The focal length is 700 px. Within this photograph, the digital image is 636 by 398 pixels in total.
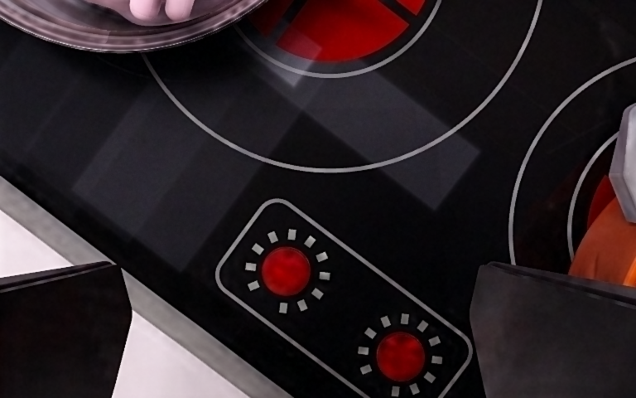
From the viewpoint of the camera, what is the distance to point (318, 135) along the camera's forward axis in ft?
0.568

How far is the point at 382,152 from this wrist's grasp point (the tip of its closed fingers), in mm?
75

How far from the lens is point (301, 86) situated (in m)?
0.173

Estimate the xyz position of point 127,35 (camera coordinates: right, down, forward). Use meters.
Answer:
(-0.040, -0.035, 0.147)

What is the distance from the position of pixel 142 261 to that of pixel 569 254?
0.351ft

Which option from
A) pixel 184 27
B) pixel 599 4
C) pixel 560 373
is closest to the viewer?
pixel 560 373

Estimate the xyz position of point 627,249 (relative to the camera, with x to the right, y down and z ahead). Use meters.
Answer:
(0.061, 0.010, 0.138)

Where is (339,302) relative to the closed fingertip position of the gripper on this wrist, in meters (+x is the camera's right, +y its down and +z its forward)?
(0.008, 0.013, 0.071)

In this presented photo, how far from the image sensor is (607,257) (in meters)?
0.146

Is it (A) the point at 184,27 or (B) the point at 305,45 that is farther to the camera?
(B) the point at 305,45

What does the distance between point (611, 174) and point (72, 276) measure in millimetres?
107

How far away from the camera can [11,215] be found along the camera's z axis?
177mm

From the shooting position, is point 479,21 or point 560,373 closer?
point 560,373

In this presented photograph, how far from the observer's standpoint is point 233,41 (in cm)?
17.2

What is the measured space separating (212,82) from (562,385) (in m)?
0.125

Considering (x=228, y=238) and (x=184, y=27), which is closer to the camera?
(x=184, y=27)

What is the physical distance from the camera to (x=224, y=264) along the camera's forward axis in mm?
176

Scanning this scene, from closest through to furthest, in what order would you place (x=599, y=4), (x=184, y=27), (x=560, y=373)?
1. (x=560, y=373)
2. (x=184, y=27)
3. (x=599, y=4)

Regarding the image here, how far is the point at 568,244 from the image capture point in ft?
0.567

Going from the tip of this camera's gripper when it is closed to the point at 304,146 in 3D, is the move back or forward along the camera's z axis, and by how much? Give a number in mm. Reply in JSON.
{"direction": "forward", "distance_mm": 69}

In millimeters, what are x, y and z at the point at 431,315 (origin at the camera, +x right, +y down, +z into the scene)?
(29, 29, 175)

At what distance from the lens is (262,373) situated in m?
0.177

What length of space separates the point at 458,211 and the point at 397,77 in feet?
0.119

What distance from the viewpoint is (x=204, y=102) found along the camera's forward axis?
17.4cm

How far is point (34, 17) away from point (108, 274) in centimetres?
7.7

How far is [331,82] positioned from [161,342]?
80 millimetres

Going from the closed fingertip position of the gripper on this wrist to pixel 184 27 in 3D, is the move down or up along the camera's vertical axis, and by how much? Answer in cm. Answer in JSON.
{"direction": "up", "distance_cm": 4.9}
